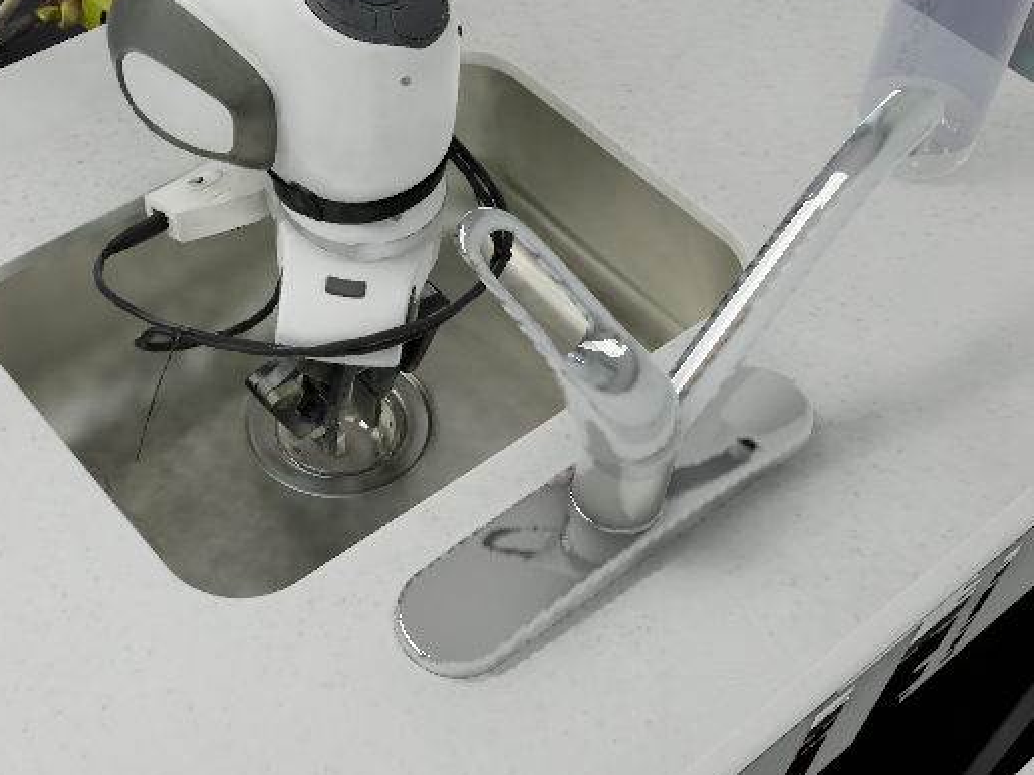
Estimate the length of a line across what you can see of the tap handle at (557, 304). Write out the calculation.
Physical size ≈ 12.7 cm
Edges: (496, 208), (652, 453)
Size in the image = sqrt((652 - 496)^2 + (453 - 208)^2) = 290 px
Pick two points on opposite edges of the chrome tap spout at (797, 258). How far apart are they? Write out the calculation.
Physical size ≈ 2.5 cm
Edges: (770, 236), (813, 271)
Size in the image = sqrt((813 - 770)^2 + (271 - 236)^2) = 55 px
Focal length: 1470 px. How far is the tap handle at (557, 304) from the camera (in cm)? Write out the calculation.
Distance from the camera = focal length * physical size / size in the image = 1470 * 12.7 / 290 = 64.4 cm
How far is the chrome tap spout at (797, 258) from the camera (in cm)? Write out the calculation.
Distance from the camera = focal length * physical size / size in the image = 1470 * 2.5 / 55 = 66.8 cm
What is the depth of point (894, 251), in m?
0.834
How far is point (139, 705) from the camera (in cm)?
64.8
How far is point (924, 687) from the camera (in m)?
1.283
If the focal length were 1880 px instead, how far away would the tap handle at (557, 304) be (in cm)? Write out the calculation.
Distance from the camera = focal length * physical size / size in the image = 1880 * 12.7 / 290 = 82.3 cm
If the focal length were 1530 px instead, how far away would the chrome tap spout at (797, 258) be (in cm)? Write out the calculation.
Distance from the camera = focal length * physical size / size in the image = 1530 * 2.5 / 55 = 69.5 cm
